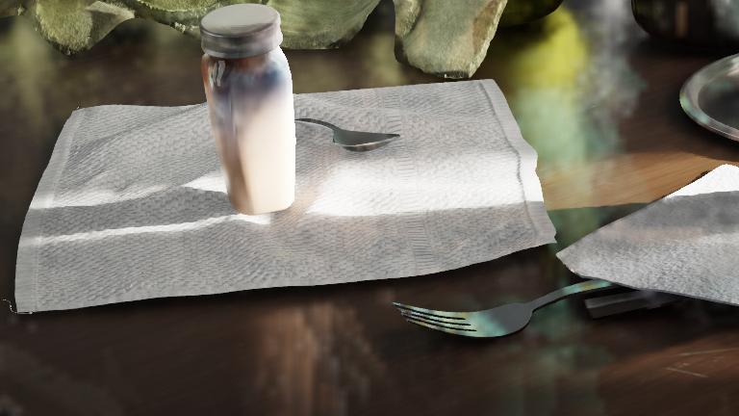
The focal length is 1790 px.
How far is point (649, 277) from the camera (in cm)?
83.1
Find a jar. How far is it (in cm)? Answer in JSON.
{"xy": [253, 178], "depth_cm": 93.8}
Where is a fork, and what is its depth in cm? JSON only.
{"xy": [488, 328], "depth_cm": 81.5}
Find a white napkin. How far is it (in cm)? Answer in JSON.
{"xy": [663, 257], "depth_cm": 85.4}
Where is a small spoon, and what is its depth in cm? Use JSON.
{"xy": [351, 141], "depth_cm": 104.1}
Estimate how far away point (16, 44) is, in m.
1.295
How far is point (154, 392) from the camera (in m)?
0.789
